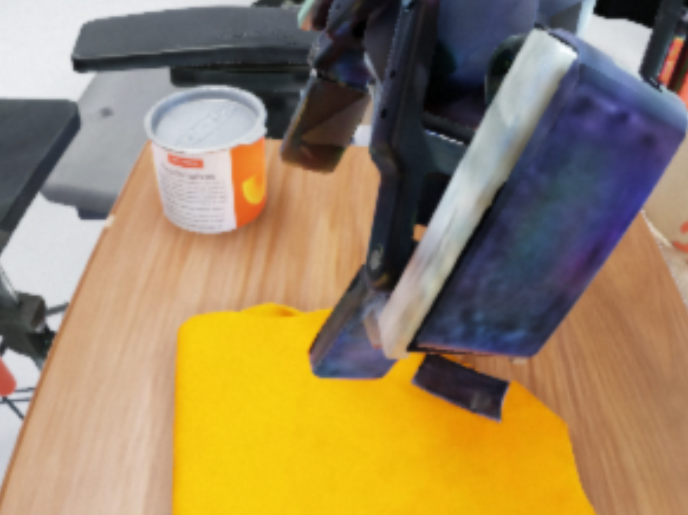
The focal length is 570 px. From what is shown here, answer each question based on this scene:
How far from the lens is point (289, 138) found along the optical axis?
0.659 ft

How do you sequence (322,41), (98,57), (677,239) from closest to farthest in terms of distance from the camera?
1. (322,41)
2. (677,239)
3. (98,57)

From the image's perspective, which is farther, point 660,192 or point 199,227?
point 660,192

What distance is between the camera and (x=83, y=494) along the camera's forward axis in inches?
7.93

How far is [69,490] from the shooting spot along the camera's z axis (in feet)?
0.662

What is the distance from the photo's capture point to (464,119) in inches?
4.76

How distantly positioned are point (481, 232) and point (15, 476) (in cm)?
22.0

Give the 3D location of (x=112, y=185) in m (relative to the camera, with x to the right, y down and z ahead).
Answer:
(-0.281, -0.083, 0.646)

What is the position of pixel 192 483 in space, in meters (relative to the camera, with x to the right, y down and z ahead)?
(-0.056, 0.086, 0.198)

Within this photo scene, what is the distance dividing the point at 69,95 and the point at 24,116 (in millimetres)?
1587

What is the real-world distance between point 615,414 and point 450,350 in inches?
7.48

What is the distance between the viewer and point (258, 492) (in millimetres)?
197

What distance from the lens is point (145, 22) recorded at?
1.482 ft

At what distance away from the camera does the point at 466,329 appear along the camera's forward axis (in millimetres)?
95

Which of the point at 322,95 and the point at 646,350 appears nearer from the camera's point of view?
the point at 322,95

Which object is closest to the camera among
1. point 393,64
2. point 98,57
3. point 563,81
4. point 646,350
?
point 563,81

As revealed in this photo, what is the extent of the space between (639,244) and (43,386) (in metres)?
0.344

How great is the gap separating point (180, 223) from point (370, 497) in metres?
0.183

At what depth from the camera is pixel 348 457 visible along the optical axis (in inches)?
8.14

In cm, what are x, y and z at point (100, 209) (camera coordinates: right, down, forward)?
(-30.3, -5.5, 66.1)

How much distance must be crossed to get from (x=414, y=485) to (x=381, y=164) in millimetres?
136

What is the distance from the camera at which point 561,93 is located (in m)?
0.071

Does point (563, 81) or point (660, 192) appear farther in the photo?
point (660, 192)
